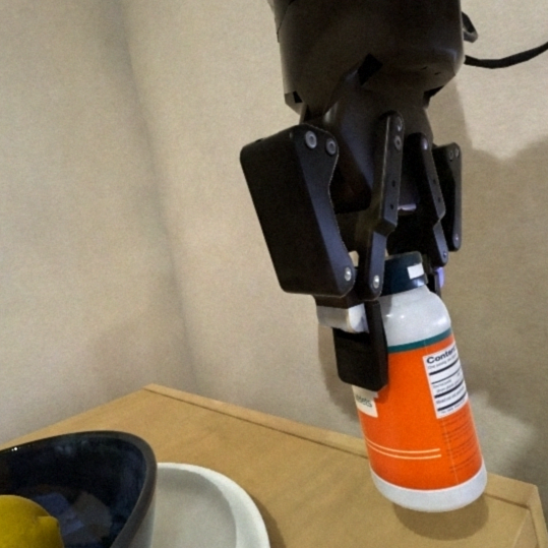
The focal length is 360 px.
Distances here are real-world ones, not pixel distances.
Tell me how far it is between the spot at pixel <314, 310> and the spot at pixel <86, 333>. Round it.
0.39 meters

Please tell me whether the spot at pixel <86, 333> or the spot at pixel <402, 198> is farther from the camera.
the spot at pixel <86, 333>

is the spot at pixel <475, 61> more distant from the lens than the spot at pixel <483, 321>
no

Please tell me whether the spot at pixel <208, 284> or the spot at pixel <314, 310> is farther from the camera.
the spot at pixel <208, 284>

Could you estimate how far the spot at pixel <202, 180> is from the camera? Round it.
0.58 meters

Checking: how far is the spot at pixel <402, 198> from the spot at pixel <202, 180>? Round it.
0.47 meters

Calculate the distance from the spot at pixel <475, 61> to the spot at pixel <208, 284>. Round it.
0.49 meters

